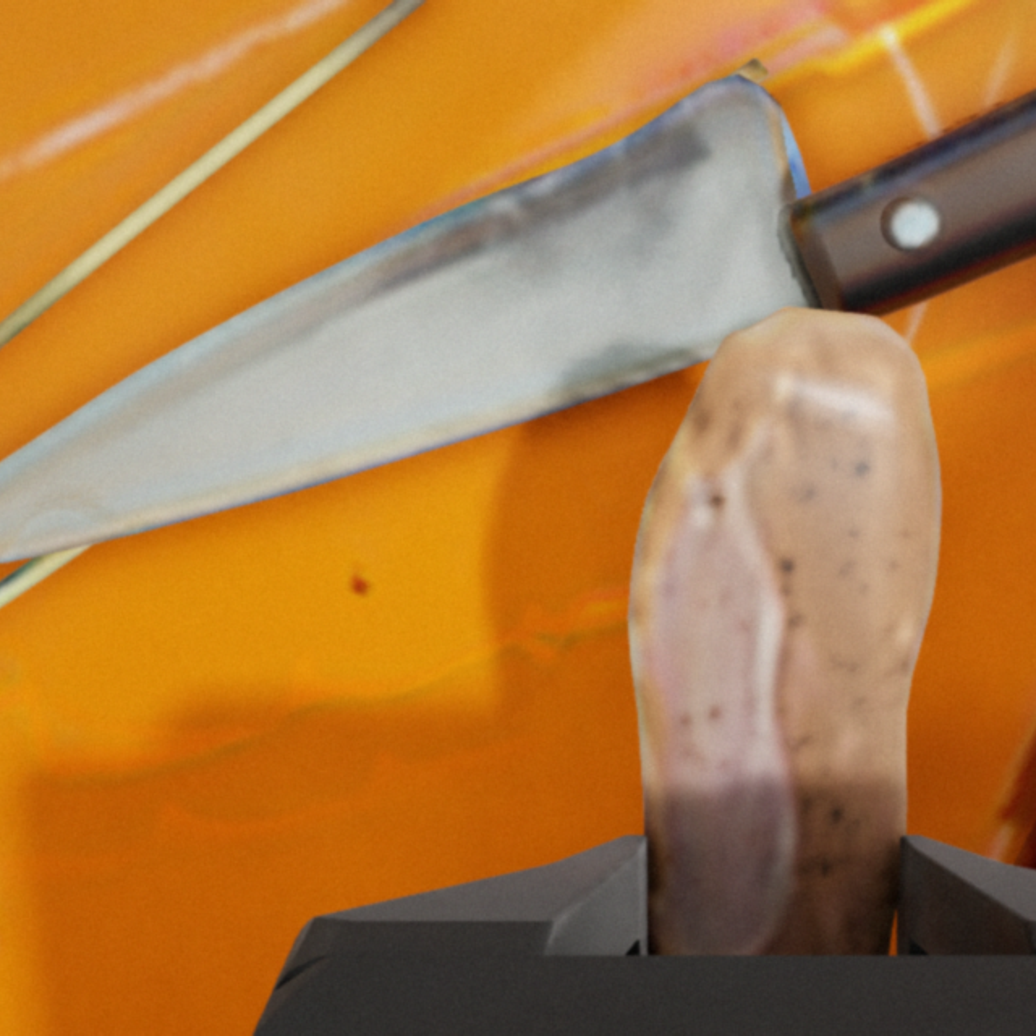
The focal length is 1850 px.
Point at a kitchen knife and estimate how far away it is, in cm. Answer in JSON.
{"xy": [690, 199], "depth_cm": 27.4}
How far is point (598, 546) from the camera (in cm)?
28.9
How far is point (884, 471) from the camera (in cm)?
20.2
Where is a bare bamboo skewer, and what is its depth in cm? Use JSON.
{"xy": [287, 106], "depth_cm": 27.5}
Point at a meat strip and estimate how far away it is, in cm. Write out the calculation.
Position in the image: (787, 656)
Opposite edges: (628, 621), (919, 650)
Size in pixels = √((919 − 628)² + (650 − 621)²) = 292 px
Real size ≈ 3.2 cm
Depth = focal length × real size / size in pixels = 1850 × 3.2 / 292 = 20.3 cm
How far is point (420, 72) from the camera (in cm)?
27.9
